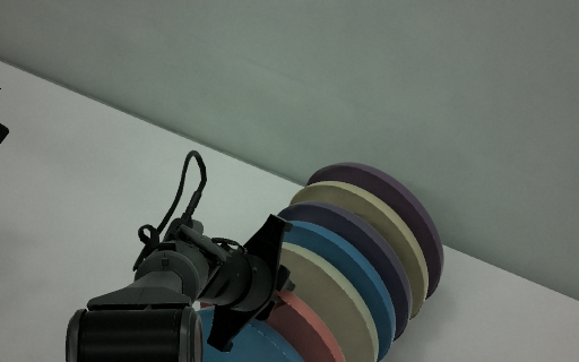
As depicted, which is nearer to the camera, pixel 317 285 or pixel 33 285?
pixel 317 285

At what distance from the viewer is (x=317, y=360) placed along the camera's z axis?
1623mm

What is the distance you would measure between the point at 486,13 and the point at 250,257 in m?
0.366

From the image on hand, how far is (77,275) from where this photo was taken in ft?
6.212

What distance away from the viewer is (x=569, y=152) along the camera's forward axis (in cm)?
165.2

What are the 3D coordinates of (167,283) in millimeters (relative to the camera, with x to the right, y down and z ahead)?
(-98, 82, 1213)

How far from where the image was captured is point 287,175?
1.979 meters

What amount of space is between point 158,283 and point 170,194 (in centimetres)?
77.3

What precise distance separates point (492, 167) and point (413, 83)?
0.136m

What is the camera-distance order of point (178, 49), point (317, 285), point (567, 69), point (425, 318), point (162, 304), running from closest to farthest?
1. point (162, 304)
2. point (567, 69)
3. point (317, 285)
4. point (425, 318)
5. point (178, 49)

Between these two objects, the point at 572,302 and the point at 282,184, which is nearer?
the point at 572,302

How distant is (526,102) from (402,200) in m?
0.192

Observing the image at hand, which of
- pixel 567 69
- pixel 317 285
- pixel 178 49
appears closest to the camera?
pixel 567 69

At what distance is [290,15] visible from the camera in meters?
1.761

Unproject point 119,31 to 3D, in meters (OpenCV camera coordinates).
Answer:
(-0.223, -0.196, 1.974)

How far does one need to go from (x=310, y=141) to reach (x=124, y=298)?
2.497ft

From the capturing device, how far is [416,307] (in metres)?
1.748

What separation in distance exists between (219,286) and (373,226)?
357mm

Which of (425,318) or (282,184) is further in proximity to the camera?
(282,184)

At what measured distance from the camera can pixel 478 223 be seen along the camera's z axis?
1.822 meters

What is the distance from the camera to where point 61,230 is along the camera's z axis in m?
1.948

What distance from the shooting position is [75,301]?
1.865m

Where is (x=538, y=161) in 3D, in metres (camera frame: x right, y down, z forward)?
(0.279, -0.022, 1.689)
